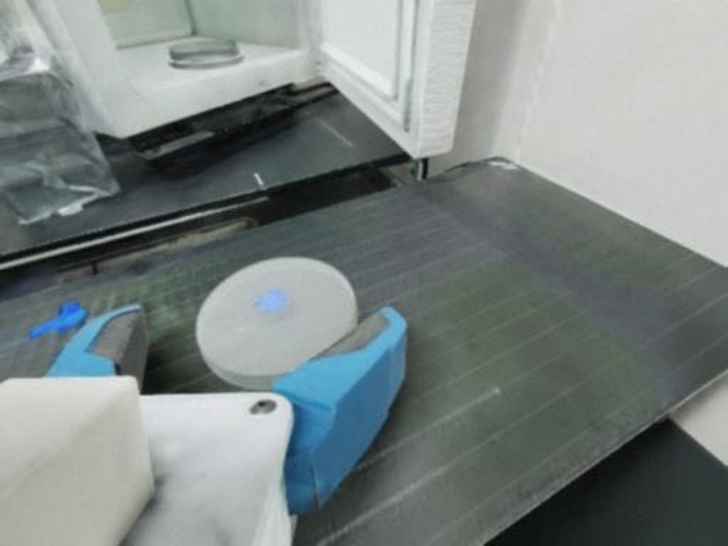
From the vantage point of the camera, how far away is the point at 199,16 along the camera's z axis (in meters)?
0.586

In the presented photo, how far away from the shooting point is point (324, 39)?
0.468 meters

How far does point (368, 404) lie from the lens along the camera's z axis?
0.394 feet

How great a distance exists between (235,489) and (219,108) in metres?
0.546

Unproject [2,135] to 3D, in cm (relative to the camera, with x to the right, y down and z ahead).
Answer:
(-28.8, -10.9, 27.4)

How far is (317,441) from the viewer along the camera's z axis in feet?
0.308

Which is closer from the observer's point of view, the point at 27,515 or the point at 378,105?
the point at 27,515

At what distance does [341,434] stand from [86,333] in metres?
0.122

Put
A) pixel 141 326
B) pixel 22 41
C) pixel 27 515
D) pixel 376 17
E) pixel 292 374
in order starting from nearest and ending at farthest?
pixel 27 515 → pixel 292 374 → pixel 141 326 → pixel 376 17 → pixel 22 41

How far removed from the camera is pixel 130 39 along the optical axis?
1.763ft

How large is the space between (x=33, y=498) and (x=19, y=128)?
0.363m

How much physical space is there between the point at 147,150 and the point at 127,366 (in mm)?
316

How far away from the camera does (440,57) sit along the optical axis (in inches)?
10.02

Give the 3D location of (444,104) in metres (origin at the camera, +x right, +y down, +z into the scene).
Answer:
(0.065, -0.137, 0.279)

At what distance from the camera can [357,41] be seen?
0.363 meters

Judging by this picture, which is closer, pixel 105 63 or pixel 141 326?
pixel 141 326

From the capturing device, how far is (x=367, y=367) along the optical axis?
0.120m

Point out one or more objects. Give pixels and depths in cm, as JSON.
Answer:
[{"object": "clear petri dish", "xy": [199, 57], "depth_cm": 40.5}]
